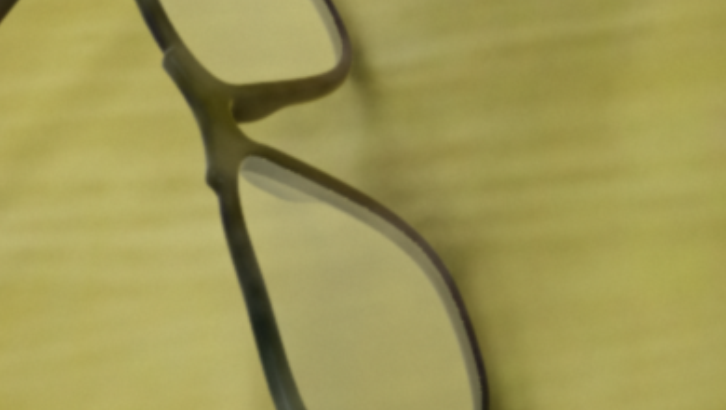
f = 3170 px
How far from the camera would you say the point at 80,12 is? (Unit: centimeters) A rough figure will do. 58
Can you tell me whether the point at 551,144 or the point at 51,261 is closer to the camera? point at 551,144
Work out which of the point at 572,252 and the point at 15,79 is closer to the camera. point at 572,252
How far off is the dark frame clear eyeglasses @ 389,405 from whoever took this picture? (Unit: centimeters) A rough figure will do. 45
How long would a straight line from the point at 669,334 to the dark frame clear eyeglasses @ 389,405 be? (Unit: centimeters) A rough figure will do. 4
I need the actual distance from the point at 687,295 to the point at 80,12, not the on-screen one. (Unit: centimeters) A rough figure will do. 17
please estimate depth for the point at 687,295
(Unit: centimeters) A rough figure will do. 45
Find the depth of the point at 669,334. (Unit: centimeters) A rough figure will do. 45
